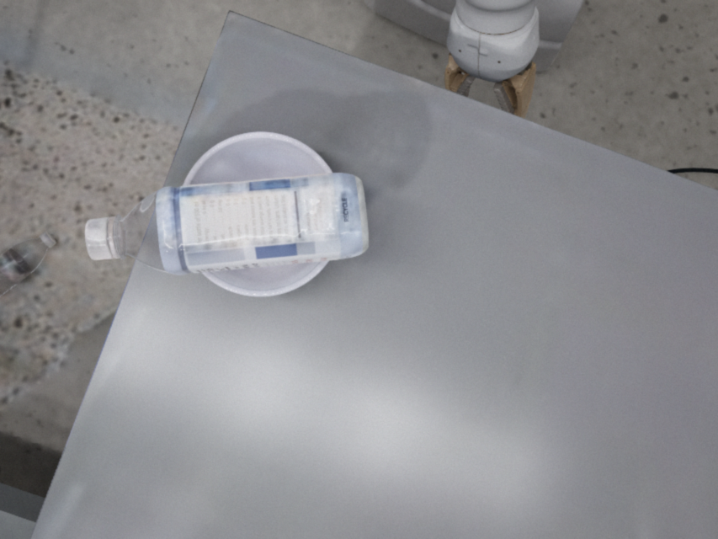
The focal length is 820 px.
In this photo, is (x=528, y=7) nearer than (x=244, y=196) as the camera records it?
No

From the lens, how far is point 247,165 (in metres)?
0.68

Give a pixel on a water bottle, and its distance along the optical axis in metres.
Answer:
[35,250], 1.487 metres

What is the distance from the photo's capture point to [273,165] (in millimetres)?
679

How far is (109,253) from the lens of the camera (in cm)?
58.8

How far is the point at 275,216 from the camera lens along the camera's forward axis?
1.882 ft

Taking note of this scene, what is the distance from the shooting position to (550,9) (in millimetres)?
1358

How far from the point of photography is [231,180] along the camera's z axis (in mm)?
681

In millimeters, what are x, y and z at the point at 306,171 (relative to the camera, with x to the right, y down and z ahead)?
(-43, -80, 669)

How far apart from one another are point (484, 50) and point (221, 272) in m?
0.36

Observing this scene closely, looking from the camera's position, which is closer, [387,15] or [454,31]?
[454,31]

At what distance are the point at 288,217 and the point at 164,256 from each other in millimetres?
90

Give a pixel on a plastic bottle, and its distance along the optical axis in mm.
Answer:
(268, 221), 573 mm

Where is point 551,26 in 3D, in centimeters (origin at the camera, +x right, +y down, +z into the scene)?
(33.0, -41.6, 139.5)

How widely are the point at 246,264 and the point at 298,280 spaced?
5.7cm

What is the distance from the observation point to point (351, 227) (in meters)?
0.58

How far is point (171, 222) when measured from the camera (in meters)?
0.57

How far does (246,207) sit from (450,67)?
406mm

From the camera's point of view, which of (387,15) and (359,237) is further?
(387,15)
